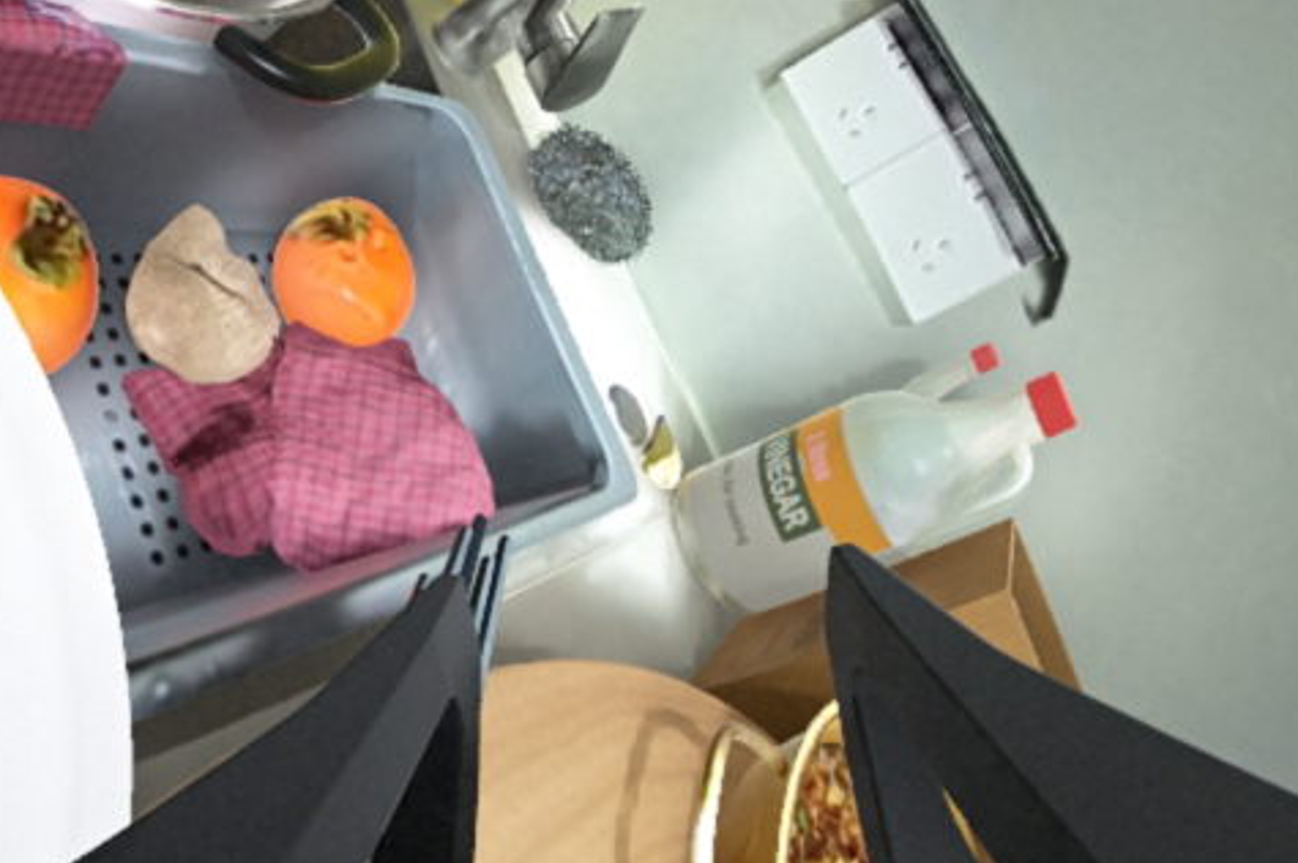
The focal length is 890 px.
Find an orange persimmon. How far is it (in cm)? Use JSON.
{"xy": [318, 277], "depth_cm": 40.1}
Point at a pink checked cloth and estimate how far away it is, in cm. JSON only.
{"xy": [389, 479], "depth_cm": 38.8}
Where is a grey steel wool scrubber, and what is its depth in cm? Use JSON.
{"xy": [602, 230], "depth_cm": 50.0}
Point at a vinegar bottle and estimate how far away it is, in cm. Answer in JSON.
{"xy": [818, 492], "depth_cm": 43.3}
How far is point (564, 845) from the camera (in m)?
0.21
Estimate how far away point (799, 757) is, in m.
0.26
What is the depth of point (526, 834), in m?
0.20
